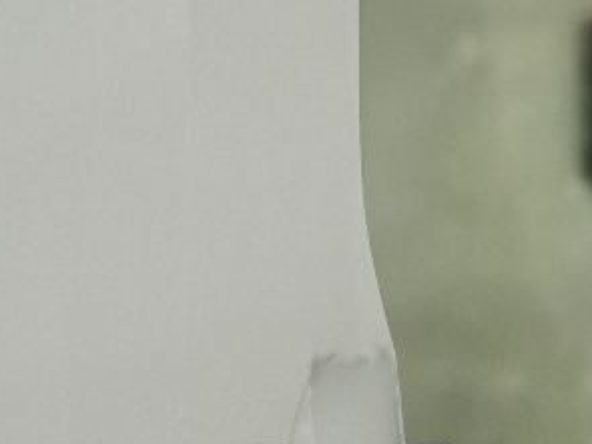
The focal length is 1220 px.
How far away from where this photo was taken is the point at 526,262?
0.459 ft

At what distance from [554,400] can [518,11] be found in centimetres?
4.5

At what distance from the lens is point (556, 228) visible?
0.141 m

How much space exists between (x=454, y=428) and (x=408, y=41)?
0.148 ft

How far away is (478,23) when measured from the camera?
0.145 meters

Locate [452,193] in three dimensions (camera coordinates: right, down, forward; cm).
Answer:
(1.8, -0.3, 14.1)

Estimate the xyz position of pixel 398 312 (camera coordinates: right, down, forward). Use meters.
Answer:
(0.012, 0.010, 0.138)

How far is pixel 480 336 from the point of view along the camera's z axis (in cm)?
13.8

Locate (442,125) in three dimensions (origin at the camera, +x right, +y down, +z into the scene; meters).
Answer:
(0.017, -0.011, 0.143)

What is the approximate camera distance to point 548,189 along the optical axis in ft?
0.464

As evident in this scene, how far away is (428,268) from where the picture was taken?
13.9cm

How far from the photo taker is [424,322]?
13.8cm

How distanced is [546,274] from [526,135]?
1.6 centimetres

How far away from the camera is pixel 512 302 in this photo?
139 mm

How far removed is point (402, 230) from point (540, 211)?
0.016m

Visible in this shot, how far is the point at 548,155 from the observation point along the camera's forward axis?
142mm

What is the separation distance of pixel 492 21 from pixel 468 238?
0.026m
